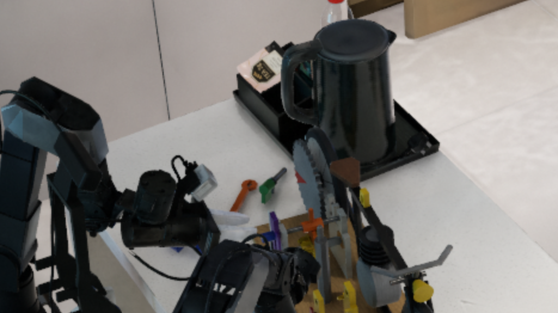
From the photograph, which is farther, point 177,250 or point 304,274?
point 177,250

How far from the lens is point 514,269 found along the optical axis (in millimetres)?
2939

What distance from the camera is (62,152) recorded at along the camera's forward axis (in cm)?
243.3

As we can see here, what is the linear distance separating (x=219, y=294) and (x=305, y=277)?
284 mm

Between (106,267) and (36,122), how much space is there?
790 millimetres

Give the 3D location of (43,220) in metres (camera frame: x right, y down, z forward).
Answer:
(-0.590, 0.160, 4.494)

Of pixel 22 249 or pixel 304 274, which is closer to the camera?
pixel 304 274

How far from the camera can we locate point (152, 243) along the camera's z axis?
2.747 m

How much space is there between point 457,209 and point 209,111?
54.8 cm

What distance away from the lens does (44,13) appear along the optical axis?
13.978ft

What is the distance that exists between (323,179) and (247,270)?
0.652 m

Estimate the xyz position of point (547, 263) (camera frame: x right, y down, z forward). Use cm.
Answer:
(44.4, 17.7, 294.5)

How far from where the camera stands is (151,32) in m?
4.438

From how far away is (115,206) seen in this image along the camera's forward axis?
8.939 ft

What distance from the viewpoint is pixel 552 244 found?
4.280 meters

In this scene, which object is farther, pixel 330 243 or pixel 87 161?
pixel 330 243

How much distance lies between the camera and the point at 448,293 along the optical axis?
2.905 metres
